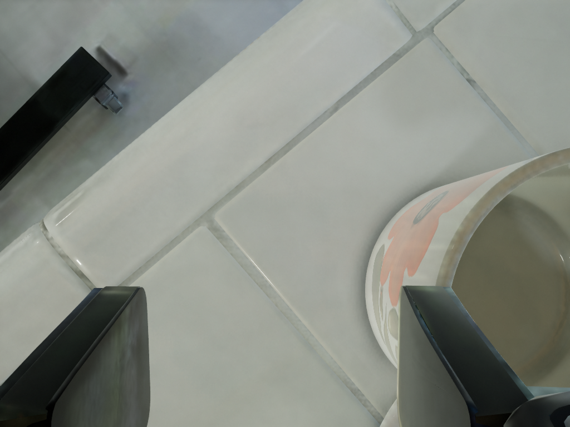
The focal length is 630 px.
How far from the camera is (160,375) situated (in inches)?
9.36

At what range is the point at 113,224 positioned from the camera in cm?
23.7

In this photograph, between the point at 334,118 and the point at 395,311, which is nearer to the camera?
the point at 395,311

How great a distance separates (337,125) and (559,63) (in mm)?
91

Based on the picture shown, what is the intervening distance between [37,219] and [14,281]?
3.196 feet

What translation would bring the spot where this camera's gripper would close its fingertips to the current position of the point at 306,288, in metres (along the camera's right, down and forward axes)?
(0.011, 0.008, 0.146)

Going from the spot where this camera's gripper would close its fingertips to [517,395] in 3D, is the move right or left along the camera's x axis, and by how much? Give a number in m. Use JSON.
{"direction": "right", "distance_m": 0.024}

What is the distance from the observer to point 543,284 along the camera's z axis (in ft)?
0.77

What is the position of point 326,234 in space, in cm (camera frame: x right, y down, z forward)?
(1.6, 0.8, 24.2)

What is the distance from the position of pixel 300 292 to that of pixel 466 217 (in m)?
0.11

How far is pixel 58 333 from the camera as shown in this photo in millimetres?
74

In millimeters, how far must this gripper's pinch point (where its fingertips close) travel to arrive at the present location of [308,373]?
150

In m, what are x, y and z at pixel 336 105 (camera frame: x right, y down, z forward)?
(0.020, -0.042, 0.244)

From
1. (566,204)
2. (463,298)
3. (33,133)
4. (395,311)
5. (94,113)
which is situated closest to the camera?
(395,311)

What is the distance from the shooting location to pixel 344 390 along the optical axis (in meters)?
0.24

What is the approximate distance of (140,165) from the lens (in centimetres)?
23.8

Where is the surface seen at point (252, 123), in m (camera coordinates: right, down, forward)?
(-0.012, -0.034, 0.240)

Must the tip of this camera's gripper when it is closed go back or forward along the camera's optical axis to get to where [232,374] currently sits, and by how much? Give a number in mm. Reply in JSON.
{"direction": "forward", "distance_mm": 144}

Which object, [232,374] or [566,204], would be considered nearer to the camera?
[566,204]

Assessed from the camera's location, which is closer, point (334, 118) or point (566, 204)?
point (566, 204)

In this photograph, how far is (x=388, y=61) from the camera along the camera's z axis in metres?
0.25

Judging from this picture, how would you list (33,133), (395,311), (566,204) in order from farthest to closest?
(33,133) → (566,204) → (395,311)

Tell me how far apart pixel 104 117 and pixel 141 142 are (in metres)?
0.96

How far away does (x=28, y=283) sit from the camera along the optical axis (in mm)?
235

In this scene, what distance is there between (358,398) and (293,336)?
1.35 inches

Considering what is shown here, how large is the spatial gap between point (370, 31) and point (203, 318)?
12.7cm

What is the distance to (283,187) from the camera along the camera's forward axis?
0.24 m
